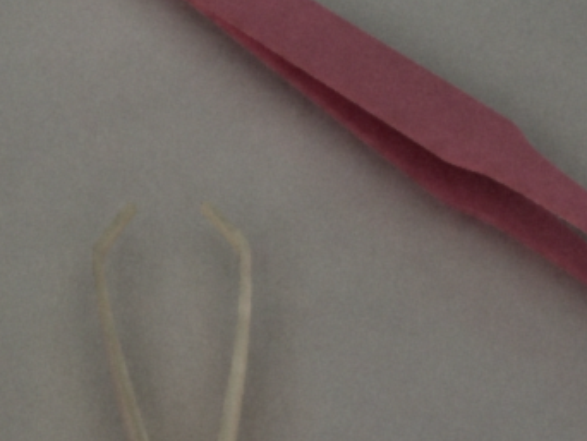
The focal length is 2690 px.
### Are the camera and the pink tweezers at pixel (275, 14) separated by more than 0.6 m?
No

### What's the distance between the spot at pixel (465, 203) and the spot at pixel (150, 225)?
0.035 m

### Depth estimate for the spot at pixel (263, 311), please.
0.286 m

